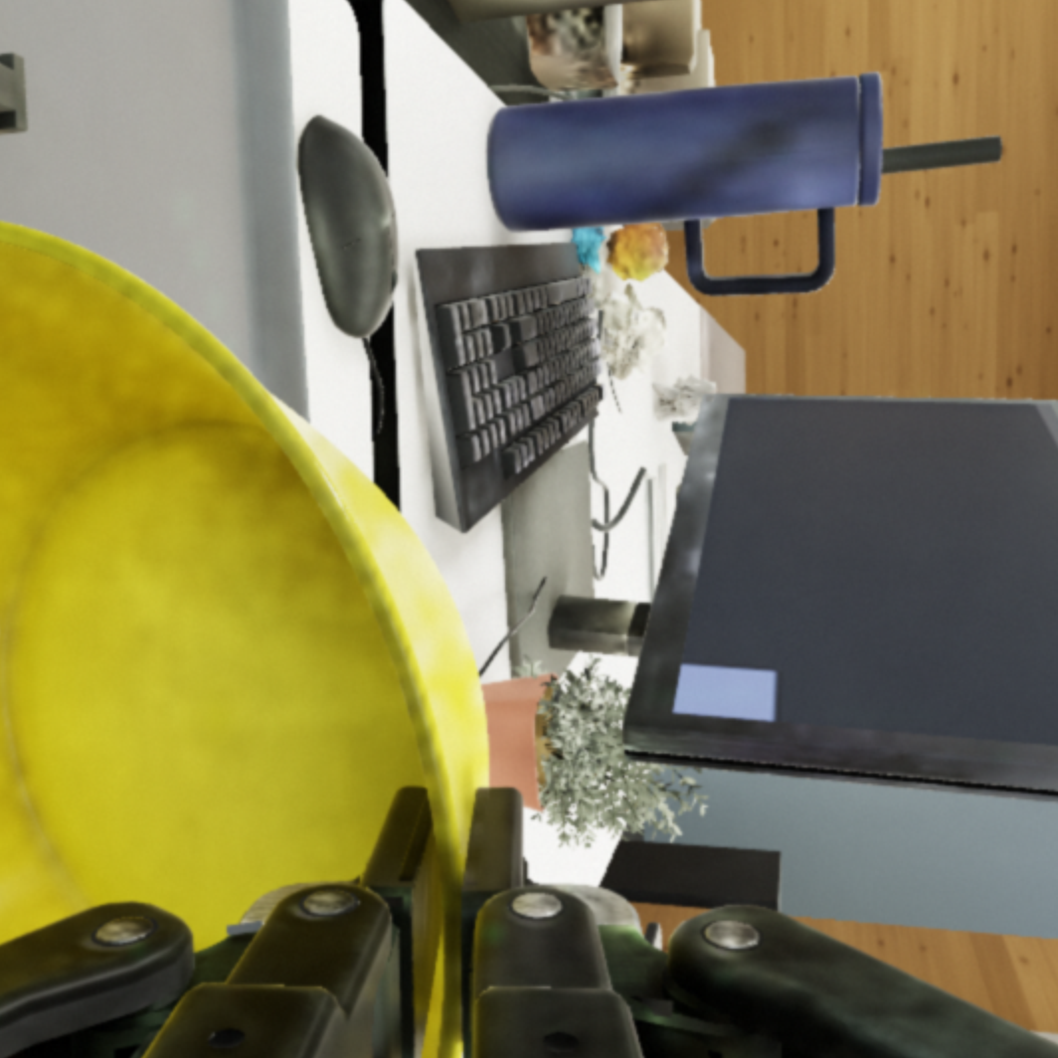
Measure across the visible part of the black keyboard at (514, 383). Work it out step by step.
True size: about 17.2 cm
Edges: (502, 245), (523, 482)
Apparent size = sqrt((523 - 502)^2 + (482 - 245)^2) = 238 px
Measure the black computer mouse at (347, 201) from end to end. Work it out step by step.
True size: about 10.4 cm
Edges: (331, 119), (373, 330)
Apparent size = sqrt((373 - 331)^2 + (330 - 119)^2) = 215 px
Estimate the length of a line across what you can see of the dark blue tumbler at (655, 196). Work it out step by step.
True size: about 25.7 cm
Edges: (493, 209), (858, 182)
Apparent size = sqrt((858 - 493)^2 + (209 - 182)^2) = 366 px
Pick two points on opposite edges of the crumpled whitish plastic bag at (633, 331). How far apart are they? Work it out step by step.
True size: about 10.4 cm
Edges: (629, 282), (637, 369)
Apparent size = sqrt((637 - 629)^2 + (369 - 282)^2) = 87 px
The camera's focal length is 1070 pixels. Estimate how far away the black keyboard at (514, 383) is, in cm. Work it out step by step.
Depth = focal length * true size / apparent size = 1070 * 17.2 / 238 = 77.3 cm
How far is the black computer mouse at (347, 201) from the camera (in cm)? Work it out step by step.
Depth = focal length * true size / apparent size = 1070 * 10.4 / 215 = 51.8 cm
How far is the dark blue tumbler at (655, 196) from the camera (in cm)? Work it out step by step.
Depth = focal length * true size / apparent size = 1070 * 25.7 / 366 = 75.1 cm
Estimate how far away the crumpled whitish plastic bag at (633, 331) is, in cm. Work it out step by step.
Depth = focal length * true size / apparent size = 1070 * 10.4 / 87 = 127.9 cm
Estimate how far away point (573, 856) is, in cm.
106.4
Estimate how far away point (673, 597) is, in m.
0.750
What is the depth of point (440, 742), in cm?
12.2
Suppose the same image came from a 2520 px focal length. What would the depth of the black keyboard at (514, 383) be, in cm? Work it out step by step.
Depth = focal length * true size / apparent size = 2520 * 17.2 / 238 = 182.1 cm
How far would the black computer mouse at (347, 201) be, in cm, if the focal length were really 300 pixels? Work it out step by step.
Depth = focal length * true size / apparent size = 300 * 10.4 / 215 = 14.5 cm
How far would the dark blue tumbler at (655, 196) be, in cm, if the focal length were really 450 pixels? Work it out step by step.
Depth = focal length * true size / apparent size = 450 * 25.7 / 366 = 31.6 cm
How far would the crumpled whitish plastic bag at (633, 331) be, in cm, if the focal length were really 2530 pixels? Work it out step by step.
Depth = focal length * true size / apparent size = 2530 * 10.4 / 87 = 302.4 cm
